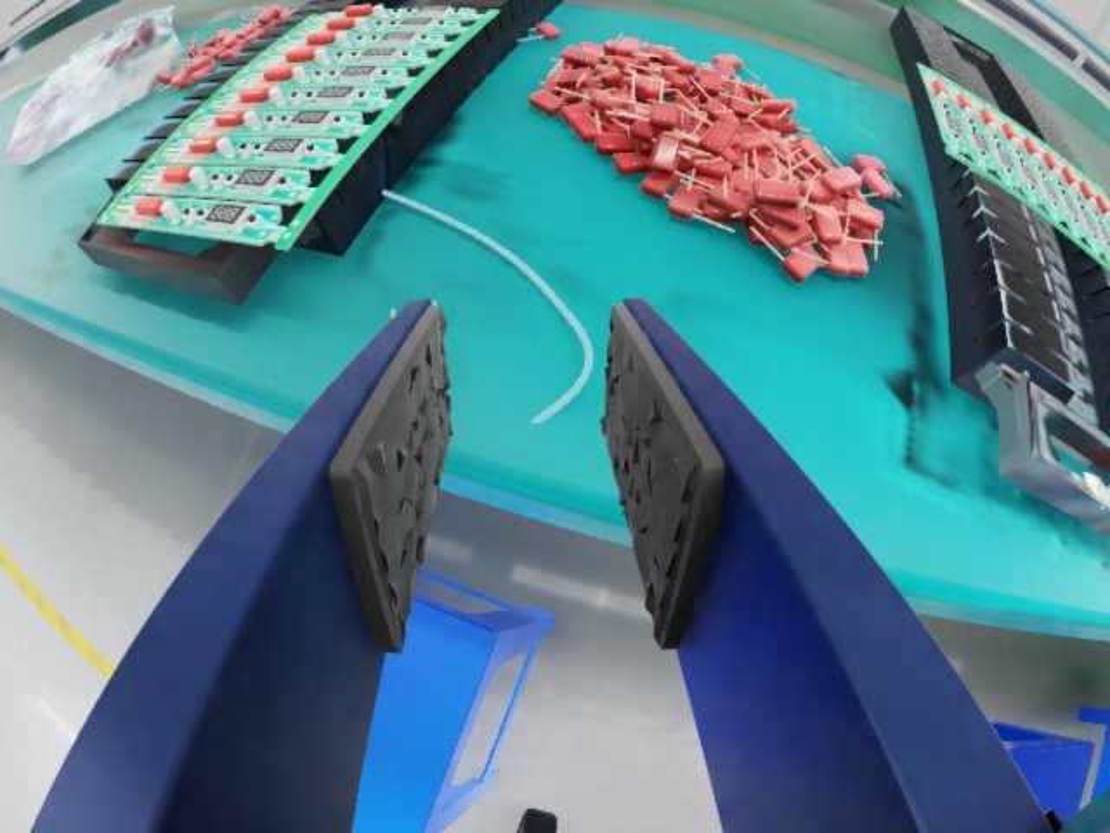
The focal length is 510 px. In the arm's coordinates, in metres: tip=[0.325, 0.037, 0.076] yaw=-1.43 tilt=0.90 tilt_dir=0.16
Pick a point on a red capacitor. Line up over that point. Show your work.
Red capacitor: at (732, 203)
Going straight down, the gripper lands at: (534, 460)
Error right in the picture ≈ 0.070 m
Error up in the picture ≈ 0.085 m
Picture right, in the arm's axes = (cos(yaw), sin(yaw)) = (cos(-1.43), sin(-1.43)) = (0.140, -0.990)
Picture up, in the arm's axes = (-sin(yaw), cos(yaw)) = (0.990, 0.140)
Move = error right × picture right + error up × picture up = 0.070 × (0.140, -0.990) + 0.085 × (0.990, 0.140) = (0.094, -0.057) m
Goal = tip + move = (0.325, 0.037) + (0.094, -0.057) = (0.419, -0.020) m
Distance to move = √(0.094² + (-0.057)²) = 0.110 m
Lined up before the move (within 0.02 m)? 0.110 ≥ 0.02, so no
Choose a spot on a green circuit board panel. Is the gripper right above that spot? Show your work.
Green circuit board panel: at (982, 129)
Going straight down, the gripper lands at: (534, 460)
Error right in the picture ≈ 0.239 m
Error up in the picture ≈ 0.159 m
Picture right, in the arm's axes = (cos(yaw), sin(yaw)) = (cos(-1.43), sin(-1.43)) = (0.140, -0.990)
Picture up, in the arm's axes = (-sin(yaw), cos(yaw)) = (0.990, 0.140)
Move = error right × picture right + error up × picture up = 0.239 × (0.140, -0.990) + 0.159 × (0.990, 0.140) = (0.191, -0.214) m
Goal = tip + move = (0.325, 0.037) + (0.191, -0.214) = (0.516, -0.177) m
Distance to move = √(0.191² + (-0.214)²) = 0.287 m
Lined up (within 0.02 m)? 0.287 ≥ 0.02, so no
